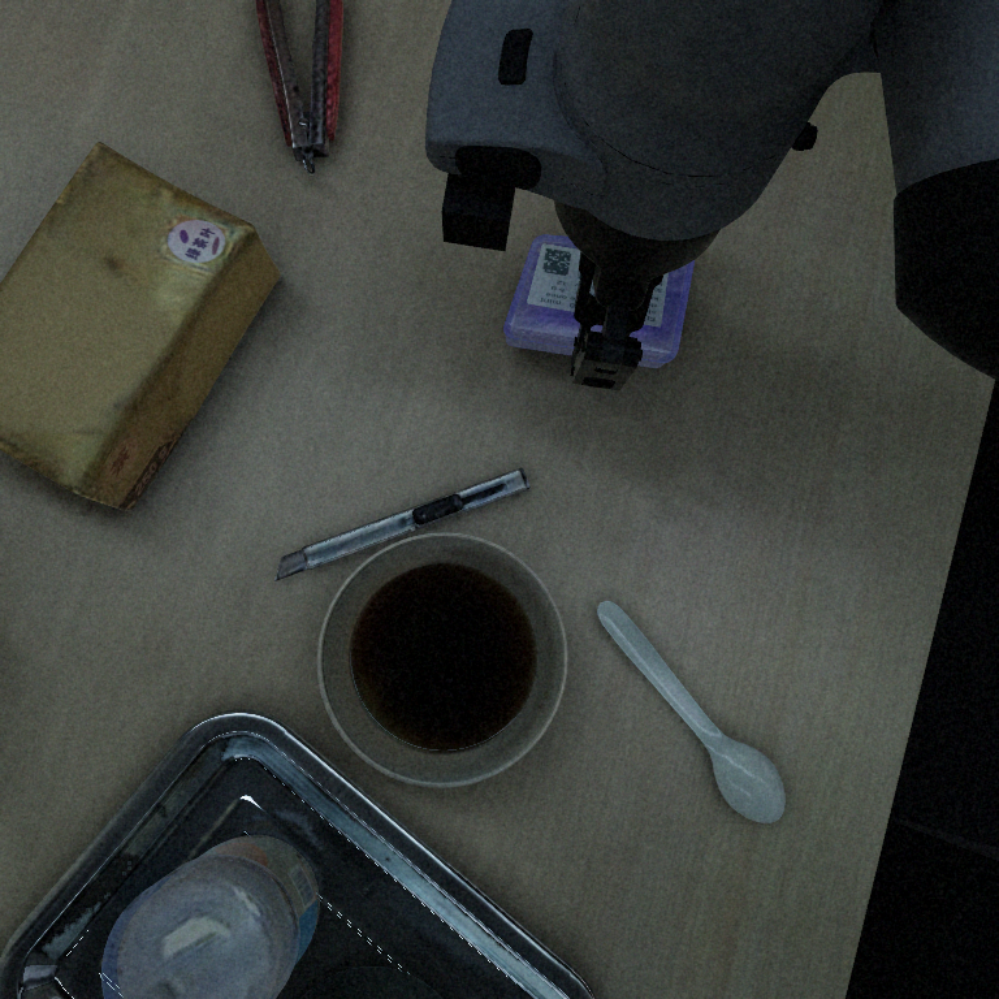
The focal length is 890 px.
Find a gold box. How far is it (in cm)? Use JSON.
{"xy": [82, 345], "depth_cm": 43.3}
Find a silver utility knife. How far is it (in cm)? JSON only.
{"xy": [380, 532], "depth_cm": 48.7}
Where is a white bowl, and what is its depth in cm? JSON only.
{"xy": [476, 664], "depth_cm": 46.1}
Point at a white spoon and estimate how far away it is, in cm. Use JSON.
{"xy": [749, 794], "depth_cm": 46.4}
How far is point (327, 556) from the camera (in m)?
0.483
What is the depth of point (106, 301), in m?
0.437
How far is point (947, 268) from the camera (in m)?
0.219
